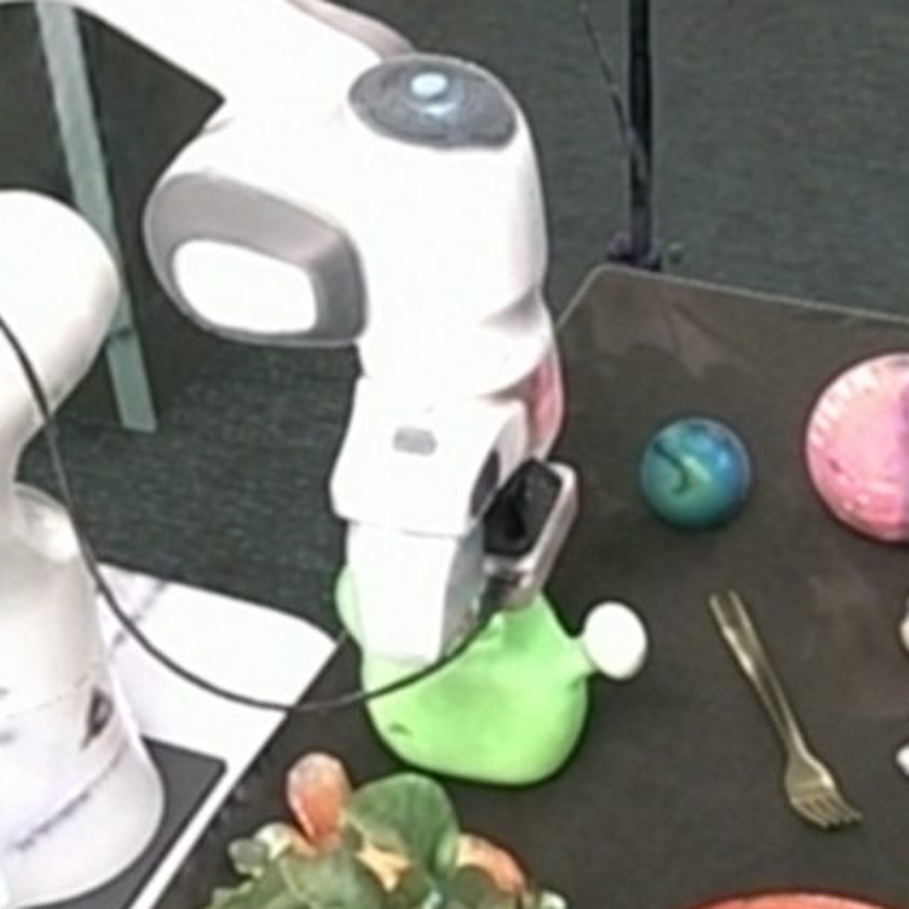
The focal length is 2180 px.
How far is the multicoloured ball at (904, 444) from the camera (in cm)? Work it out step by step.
Real size ≈ 10.4 cm
Edge pixels: (904, 356), (904, 539)
Apparent size = 539 - 356 = 183 px
Depth = focal length × real size / apparent size = 2180 × 10.4 / 183 = 123.9 cm
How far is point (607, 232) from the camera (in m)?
2.598
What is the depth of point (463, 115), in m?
0.903
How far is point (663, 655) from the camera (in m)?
1.214
